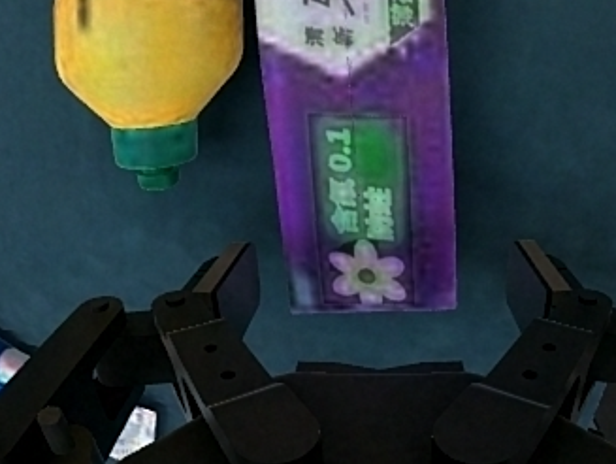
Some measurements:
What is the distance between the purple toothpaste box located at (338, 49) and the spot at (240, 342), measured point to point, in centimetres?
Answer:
8.0
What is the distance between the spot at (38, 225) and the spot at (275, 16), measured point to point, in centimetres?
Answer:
16.3
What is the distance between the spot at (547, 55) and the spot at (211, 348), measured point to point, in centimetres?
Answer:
14.5
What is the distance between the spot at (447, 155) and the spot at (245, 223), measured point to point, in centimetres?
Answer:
9.1
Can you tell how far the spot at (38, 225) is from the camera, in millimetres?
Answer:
212
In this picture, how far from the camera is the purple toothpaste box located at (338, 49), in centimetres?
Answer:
12.2
